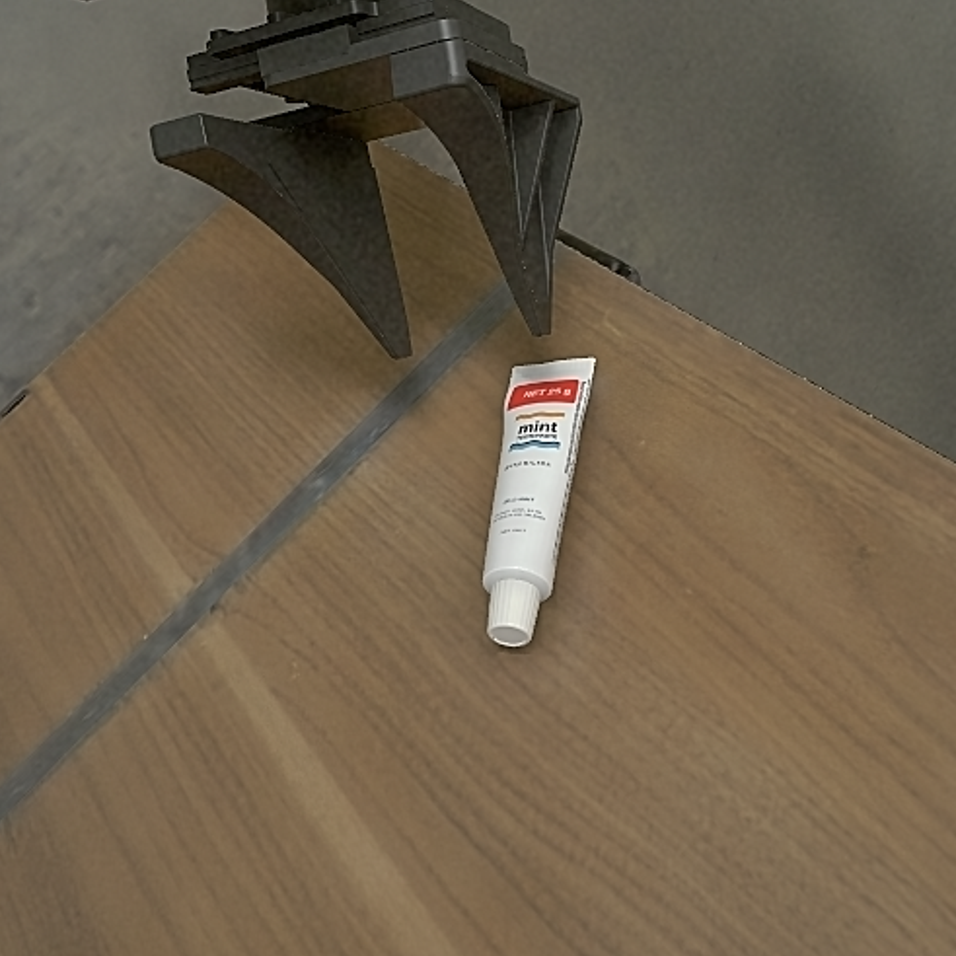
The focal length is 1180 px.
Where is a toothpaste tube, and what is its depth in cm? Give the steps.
Location: (530, 511)
Opposite edges: (498, 467), (571, 481)
Span in the image = √((571 - 498)² + (481 - 467)²) = 74 px
Actual span ≈ 2.7 cm
Distance = focal length × actual span / span in the image = 1180 × 2.7 / 74 = 43.1 cm
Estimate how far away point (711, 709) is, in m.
0.358
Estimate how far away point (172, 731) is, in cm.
44.8
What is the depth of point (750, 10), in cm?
81.7
